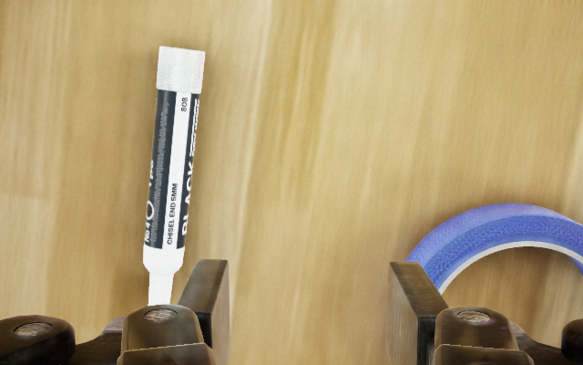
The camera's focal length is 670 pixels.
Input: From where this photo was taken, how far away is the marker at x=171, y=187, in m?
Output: The marker at x=171, y=187 is at a depth of 0.269 meters.
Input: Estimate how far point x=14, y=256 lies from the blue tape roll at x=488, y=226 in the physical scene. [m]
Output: A string stretched from the blue tape roll at x=488, y=226 to point x=14, y=256 would measure 0.202 meters.
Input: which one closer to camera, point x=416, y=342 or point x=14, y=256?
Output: Of point x=416, y=342 and point x=14, y=256, the lower depth value goes to point x=416, y=342.
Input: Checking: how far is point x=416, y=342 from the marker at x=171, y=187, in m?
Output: The 3D distance between point x=416, y=342 and the marker at x=171, y=187 comes to 0.170 meters.
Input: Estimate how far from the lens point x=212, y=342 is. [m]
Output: From the viewpoint of this photo, point x=212, y=342 is 0.117 meters away.
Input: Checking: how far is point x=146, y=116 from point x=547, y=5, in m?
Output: The segment joining point x=146, y=116 and point x=547, y=5 has a length of 0.173 meters.
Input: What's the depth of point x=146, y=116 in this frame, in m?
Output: Relative to the camera, point x=146, y=116 sits at a depth of 0.282 meters.
